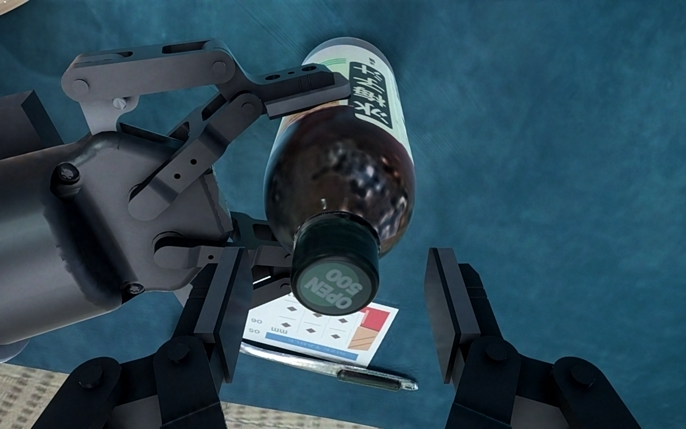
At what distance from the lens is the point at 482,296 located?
129mm

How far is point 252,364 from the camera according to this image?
48.1cm

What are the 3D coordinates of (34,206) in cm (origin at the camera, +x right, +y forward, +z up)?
(-11.1, 15.8, 0.3)

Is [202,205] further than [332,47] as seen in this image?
No

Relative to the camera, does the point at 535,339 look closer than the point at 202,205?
No

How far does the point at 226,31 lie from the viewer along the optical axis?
28.2cm

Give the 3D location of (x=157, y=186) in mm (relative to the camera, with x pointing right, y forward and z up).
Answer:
(-74, 175, 11)

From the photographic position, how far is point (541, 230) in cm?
36.8

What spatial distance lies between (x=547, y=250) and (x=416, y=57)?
207 mm

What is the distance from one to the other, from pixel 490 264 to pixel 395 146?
254 millimetres

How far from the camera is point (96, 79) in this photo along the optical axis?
15.4 cm

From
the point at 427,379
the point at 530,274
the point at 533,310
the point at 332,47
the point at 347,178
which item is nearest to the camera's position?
the point at 347,178

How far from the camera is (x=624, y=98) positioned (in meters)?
0.302

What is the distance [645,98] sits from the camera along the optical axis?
302 millimetres

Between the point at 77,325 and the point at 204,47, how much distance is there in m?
0.394

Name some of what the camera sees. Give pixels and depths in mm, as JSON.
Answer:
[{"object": "silver ladle", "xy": [338, 372], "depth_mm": 465}]

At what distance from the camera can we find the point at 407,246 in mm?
381

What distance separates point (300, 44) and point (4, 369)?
2.028ft
